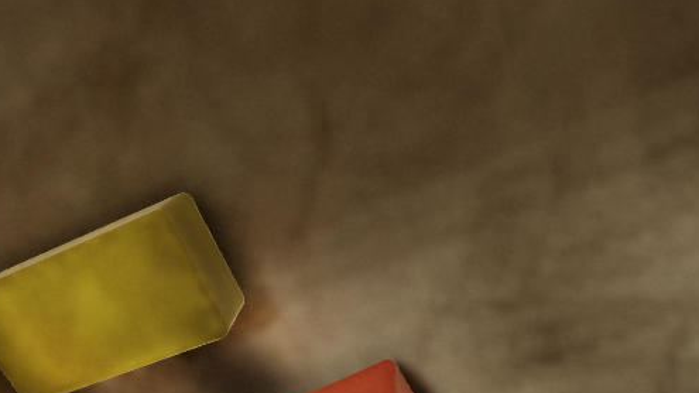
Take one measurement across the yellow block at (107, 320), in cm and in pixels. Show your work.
Actual size ~ 3.7 cm
Endpoints: (72, 240), (129, 370)
Size in pixels = sqrt((129 - 72)**2 + (370 - 240)**2) = 142 px
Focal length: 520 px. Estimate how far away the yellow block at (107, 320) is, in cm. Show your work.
Distance from the camera = focal length * actual size / size in pixels = 520 * 3.7 / 142 = 13.5 cm
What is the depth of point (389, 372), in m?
0.143
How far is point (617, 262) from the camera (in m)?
0.134
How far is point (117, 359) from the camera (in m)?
0.134
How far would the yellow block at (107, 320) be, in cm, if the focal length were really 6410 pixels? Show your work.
Distance from the camera = focal length * actual size / size in pixels = 6410 * 3.7 / 142 = 167.0 cm
